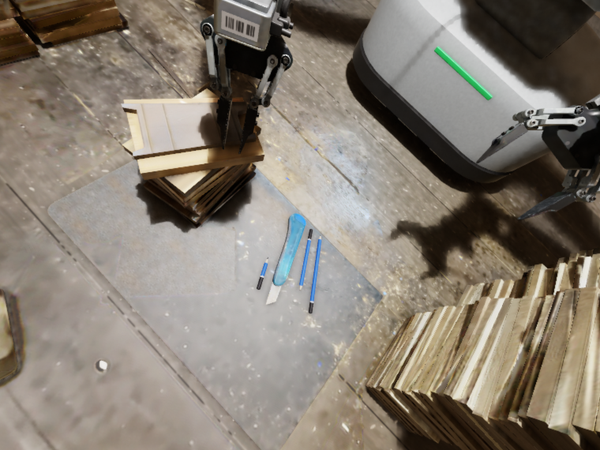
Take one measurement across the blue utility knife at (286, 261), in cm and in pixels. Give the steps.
Real size ~ 17.9 cm
Edges: (276, 300), (299, 214)
Size in the image = sqrt((299 - 276)**2 + (300 - 214)**2) = 89 px
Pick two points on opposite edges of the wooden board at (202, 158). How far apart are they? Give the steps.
Real size ~ 17.0 cm
Edges: (142, 175), (260, 143)
Size in the image = sqrt((260 - 142)**2 + (175 - 143)**2) = 122 px
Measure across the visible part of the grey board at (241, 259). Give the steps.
Real size ~ 34.4 cm
Edges: (157, 335), (297, 209)
Size in the image = sqrt((297 - 157)**2 + (335 - 209)**2) = 188 px
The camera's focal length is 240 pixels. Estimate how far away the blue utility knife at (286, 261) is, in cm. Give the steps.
Depth = focal length * real size / size in the image = 240 * 17.9 / 89 = 48.3 cm
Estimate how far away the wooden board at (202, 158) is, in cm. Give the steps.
Depth = focal length * real size / size in the image = 240 * 17.0 / 122 = 33.4 cm
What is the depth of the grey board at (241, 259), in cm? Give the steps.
Depth = focal length * real size / size in the image = 240 * 34.4 / 188 = 43.9 cm
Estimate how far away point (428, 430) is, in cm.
38.6
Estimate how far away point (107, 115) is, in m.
0.50
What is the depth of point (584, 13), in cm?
44.5
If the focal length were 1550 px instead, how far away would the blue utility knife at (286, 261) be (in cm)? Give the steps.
Depth = focal length * real size / size in the image = 1550 * 17.9 / 89 = 311.7 cm
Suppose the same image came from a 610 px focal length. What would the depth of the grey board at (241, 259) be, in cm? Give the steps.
Depth = focal length * real size / size in the image = 610 * 34.4 / 188 = 111.6 cm
